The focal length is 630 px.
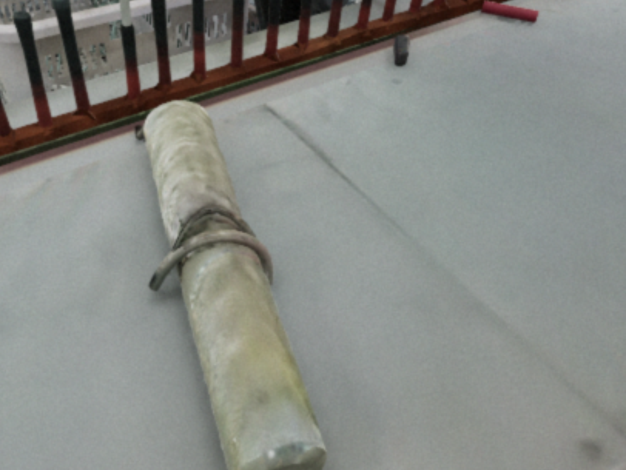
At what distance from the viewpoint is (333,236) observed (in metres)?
0.67

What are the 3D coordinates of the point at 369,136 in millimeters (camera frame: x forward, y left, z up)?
(801, -67, 120)

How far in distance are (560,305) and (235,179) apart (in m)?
0.36

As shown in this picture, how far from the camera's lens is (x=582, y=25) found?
1060mm

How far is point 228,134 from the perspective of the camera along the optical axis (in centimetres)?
77.5

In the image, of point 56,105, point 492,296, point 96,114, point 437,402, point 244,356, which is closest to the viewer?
point 244,356

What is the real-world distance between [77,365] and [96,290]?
0.280ft

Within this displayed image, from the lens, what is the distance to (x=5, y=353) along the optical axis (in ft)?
1.72

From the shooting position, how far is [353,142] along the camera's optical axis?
0.79 metres

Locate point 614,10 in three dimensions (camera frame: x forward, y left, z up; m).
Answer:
(1.108, -0.481, 0.360)

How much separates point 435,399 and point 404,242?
186 mm

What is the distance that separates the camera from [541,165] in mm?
794

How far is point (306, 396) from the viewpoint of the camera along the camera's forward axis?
470mm

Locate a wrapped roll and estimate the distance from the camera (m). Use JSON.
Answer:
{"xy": [270, 393], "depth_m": 0.452}

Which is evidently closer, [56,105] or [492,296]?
[492,296]

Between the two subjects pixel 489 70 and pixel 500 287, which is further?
pixel 489 70

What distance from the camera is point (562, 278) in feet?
2.18

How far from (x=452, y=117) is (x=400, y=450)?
0.48 metres
